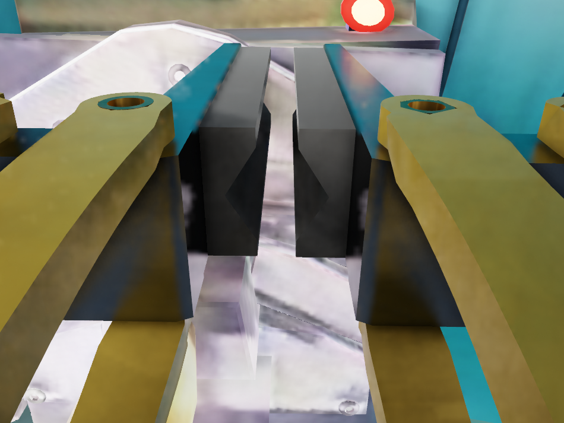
How far back from the lens is the point at (515, 69)?
=> 22.5 centimetres
How far into the scene is the point at (209, 207), counting from the camera?
=> 7.1 centimetres
In terms of distance from the camera, does the point at (406, 9) exceed the point at (472, 98)? Write 1 for yes and 0 for no.
=> 0
